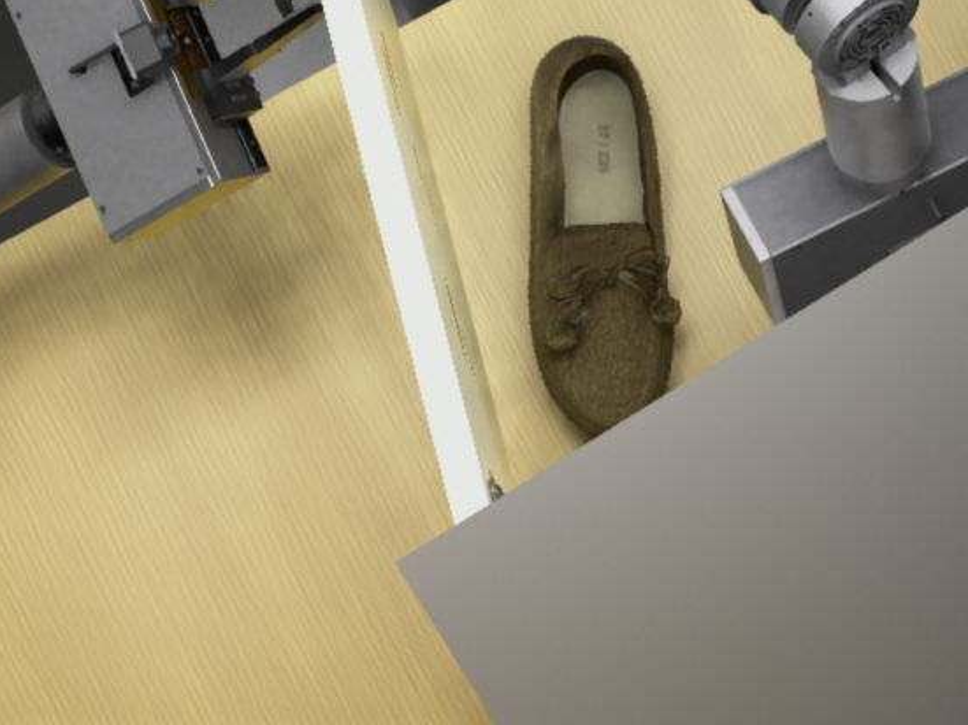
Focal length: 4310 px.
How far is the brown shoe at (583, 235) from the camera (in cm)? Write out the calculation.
Actual span ~ 8.1 cm
Opposite edges: (529, 244), (662, 224)
Span in pixels = sqrt((662 - 529)**2 + (244 - 224)**2) = 134 px
Distance from the camera = focal length * actual span / span in pixels = 4310 * 8.1 / 134 = 260.5 cm
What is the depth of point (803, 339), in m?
1.696
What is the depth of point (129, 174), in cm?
223.7
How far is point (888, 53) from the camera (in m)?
1.924
